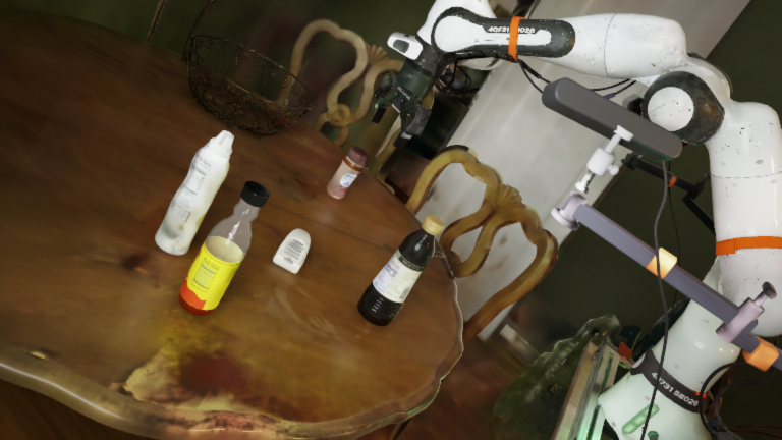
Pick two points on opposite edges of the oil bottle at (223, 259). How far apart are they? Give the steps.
Actual size: about 5.5 cm
Edge pixels: (201, 247), (238, 267)
Size in pixels = sqrt((238 - 201)^2 + (267 - 247)^2) = 42 px
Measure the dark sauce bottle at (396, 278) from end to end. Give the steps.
Actual size: about 18.5 cm
Edge pixels: (368, 321), (427, 232)
Size in pixels = sqrt((427 - 368)^2 + (321 - 232)^2) = 107 px
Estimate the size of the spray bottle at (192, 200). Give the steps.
Actual size: about 20.8 cm
Edge pixels: (166, 252), (228, 131)
Size in pixels = sqrt((228 - 166)^2 + (252 - 131)^2) = 136 px
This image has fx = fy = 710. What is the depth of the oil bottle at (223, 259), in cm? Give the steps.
Depth = focal length * actual size / size in pixels = 710 * 5.5 / 42 = 93.0 cm
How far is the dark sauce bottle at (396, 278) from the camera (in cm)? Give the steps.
Depth = focal length * actual size / size in pixels = 710 * 18.5 / 107 = 122.8 cm
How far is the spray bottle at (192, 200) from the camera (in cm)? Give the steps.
Depth = focal length * actual size / size in pixels = 710 * 20.8 / 136 = 108.6 cm
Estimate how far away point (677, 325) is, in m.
1.225
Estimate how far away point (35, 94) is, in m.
1.254
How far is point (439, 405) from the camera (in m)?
2.511
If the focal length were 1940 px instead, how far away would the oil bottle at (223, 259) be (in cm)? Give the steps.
Depth = focal length * actual size / size in pixels = 1940 * 5.5 / 42 = 254.0 cm
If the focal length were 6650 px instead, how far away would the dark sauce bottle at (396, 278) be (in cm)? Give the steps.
Depth = focal length * actual size / size in pixels = 6650 * 18.5 / 107 = 1149.8 cm
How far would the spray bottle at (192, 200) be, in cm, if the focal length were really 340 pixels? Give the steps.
Depth = focal length * actual size / size in pixels = 340 * 20.8 / 136 = 52.0 cm
